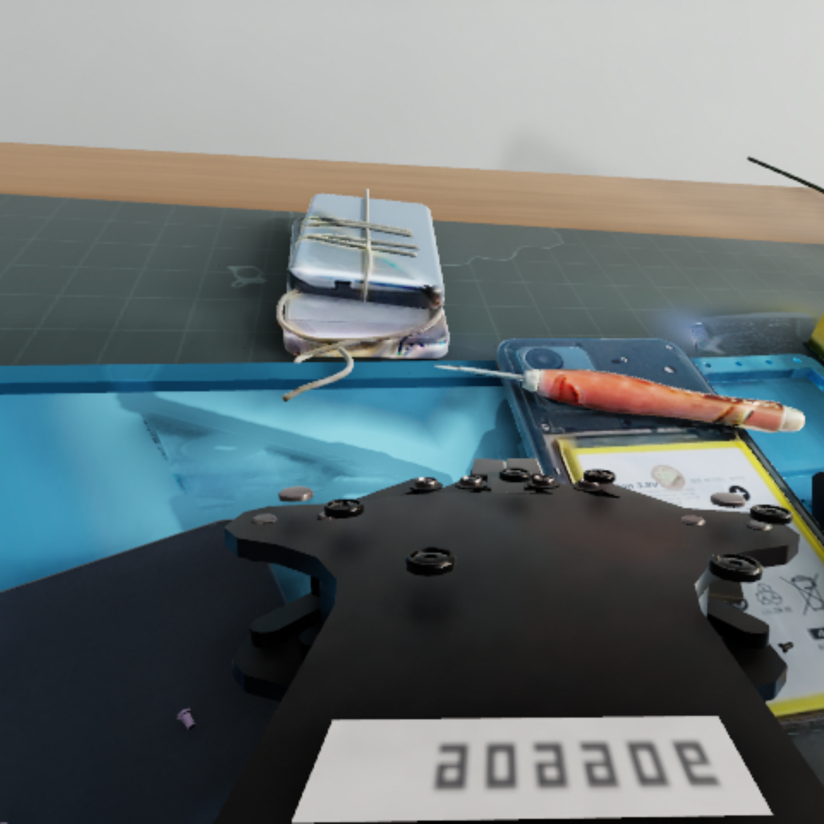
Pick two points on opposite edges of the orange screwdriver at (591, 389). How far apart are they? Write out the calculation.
Physical size: about 12.2 cm
Endpoints: (434, 367), (804, 420)
Size in the image = sqrt((804 - 434)^2 + (420 - 367)^2) = 374 px
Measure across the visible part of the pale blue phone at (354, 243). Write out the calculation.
Physical size: about 5.9 cm
Endpoints: (298, 236), (437, 255)
Size in the image = sqrt((437 - 298)^2 + (255 - 236)^2) = 140 px
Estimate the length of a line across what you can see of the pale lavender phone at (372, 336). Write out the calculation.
Physical size: about 5.9 cm
Endpoints: (285, 342), (448, 332)
Size in the image = sqrt((448 - 285)^2 + (342 - 332)^2) = 163 px
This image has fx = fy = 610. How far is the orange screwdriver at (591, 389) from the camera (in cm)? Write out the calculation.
Distance from the camera = focal length * physical size / size in the image = 610 * 12.2 / 374 = 19.9 cm
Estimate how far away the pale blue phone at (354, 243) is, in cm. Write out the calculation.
Distance from the camera = focal length * physical size / size in the image = 610 * 5.9 / 140 = 25.7 cm
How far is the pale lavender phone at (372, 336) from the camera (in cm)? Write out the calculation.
Distance from the camera = focal length * physical size / size in the image = 610 * 5.9 / 163 = 22.1 cm
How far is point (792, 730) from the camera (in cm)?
12.8
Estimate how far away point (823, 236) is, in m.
0.43
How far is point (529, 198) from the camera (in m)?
0.40
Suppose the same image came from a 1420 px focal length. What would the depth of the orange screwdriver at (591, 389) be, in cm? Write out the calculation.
Distance from the camera = focal length * physical size / size in the image = 1420 * 12.2 / 374 = 46.3 cm
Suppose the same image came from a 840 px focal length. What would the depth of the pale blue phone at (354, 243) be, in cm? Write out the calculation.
Distance from the camera = focal length * physical size / size in the image = 840 * 5.9 / 140 = 35.4 cm
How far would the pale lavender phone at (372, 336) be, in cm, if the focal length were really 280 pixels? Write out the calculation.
Distance from the camera = focal length * physical size / size in the image = 280 * 5.9 / 163 = 10.1 cm
